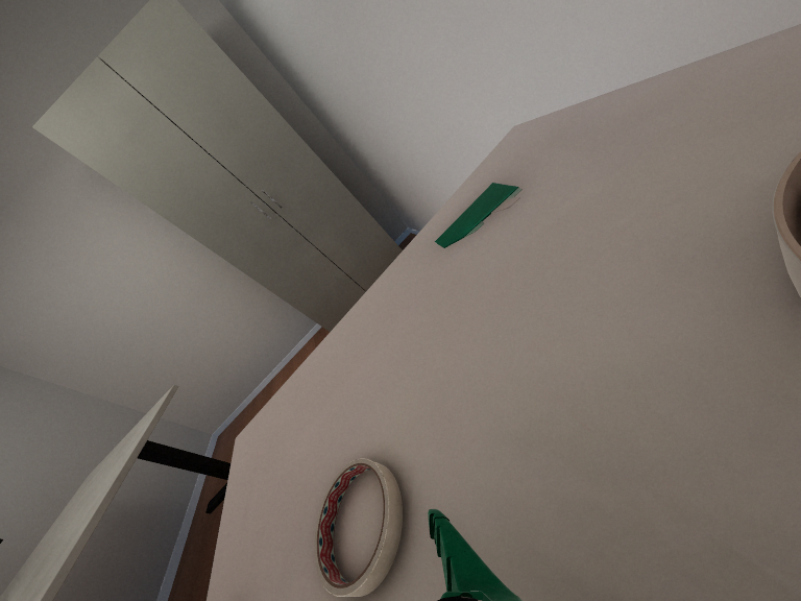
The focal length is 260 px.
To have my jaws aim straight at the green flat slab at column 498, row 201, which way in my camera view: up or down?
up
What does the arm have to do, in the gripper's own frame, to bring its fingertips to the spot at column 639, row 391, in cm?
right: 15.3, up: 6.7, forward: 1.1
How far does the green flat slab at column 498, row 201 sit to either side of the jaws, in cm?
right: 15.5
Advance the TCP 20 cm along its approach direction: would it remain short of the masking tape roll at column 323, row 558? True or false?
false
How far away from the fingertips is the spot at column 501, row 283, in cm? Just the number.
24.3
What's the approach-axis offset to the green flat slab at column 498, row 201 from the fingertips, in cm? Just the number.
23.0
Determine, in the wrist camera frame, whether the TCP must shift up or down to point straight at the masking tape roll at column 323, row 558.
down
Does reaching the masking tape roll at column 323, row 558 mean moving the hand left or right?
left
